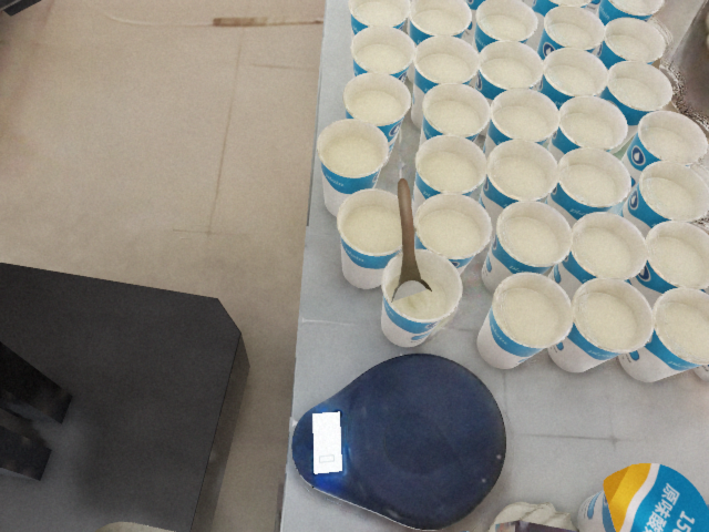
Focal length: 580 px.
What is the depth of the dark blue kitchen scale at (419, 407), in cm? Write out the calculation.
True span: about 16.0 cm
Opposite edges: (324, 400), (500, 472)
Apparent span = sqrt((500 - 324)^2 + (472 - 400)^2) = 190 px
Depth = focal length * true span / apparent span = 580 * 16.0 / 190 = 48.8 cm
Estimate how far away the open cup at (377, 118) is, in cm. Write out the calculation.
True span: about 6.3 cm
Opposite edges: (344, 104), (399, 127)
Apparent span = sqrt((399 - 344)^2 + (127 - 104)^2) = 60 px
Depth = focal length * true span / apparent span = 580 * 6.3 / 60 = 60.9 cm
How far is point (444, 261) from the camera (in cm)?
51.3
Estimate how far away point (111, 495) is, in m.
0.963
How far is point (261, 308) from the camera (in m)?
1.404
